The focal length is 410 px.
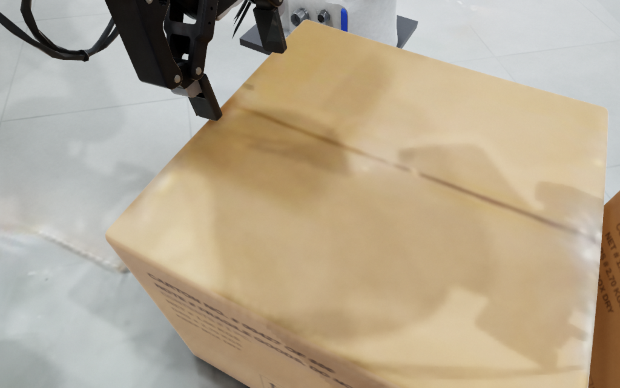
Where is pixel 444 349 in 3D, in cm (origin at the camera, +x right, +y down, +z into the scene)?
(8.6, 9.9, 26.3)

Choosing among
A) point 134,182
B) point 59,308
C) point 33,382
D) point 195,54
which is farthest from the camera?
point 134,182

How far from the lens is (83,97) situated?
34.02 inches

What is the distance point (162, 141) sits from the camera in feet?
2.617

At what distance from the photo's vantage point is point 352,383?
288 millimetres

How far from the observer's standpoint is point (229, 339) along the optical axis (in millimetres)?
370

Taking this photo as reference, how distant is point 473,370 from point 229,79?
2.630 ft

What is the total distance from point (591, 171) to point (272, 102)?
0.942ft

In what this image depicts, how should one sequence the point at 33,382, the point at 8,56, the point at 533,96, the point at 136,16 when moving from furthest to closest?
the point at 8,56
the point at 33,382
the point at 533,96
the point at 136,16

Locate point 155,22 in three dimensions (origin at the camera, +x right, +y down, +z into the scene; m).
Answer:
(-0.086, -0.096, 0.230)

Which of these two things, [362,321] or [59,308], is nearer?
[362,321]

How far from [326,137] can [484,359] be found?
0.696 feet

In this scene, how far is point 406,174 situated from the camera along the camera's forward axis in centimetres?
34.7

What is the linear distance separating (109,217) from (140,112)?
0.836 feet

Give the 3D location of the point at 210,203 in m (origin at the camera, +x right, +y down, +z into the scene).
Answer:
(-0.078, 0.007, 0.324)

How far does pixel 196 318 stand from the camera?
0.368 metres

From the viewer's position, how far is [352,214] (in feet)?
1.056

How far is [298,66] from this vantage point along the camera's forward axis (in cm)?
42.9

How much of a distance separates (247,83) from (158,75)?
168 mm

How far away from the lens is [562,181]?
34.4cm

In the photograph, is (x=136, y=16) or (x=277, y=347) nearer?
(x=136, y=16)

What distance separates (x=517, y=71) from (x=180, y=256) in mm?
935

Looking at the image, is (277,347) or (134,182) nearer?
(277,347)
